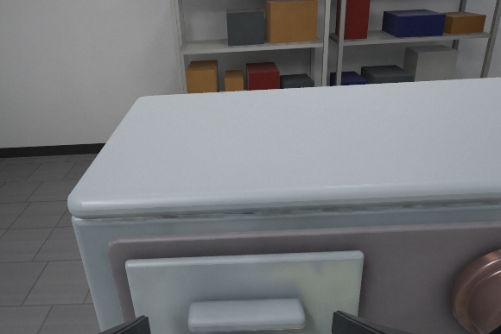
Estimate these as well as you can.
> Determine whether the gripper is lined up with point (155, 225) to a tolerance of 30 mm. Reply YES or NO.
NO
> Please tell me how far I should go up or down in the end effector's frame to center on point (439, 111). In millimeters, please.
up 52 mm
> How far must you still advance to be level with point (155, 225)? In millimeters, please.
roughly 23 mm
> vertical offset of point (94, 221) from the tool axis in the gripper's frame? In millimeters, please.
up 31 mm
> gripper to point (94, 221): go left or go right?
left
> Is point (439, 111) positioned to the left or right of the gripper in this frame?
right
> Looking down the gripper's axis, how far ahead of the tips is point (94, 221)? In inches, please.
roughly 0.9 in
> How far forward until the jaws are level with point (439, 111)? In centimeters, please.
roughly 9.9 cm
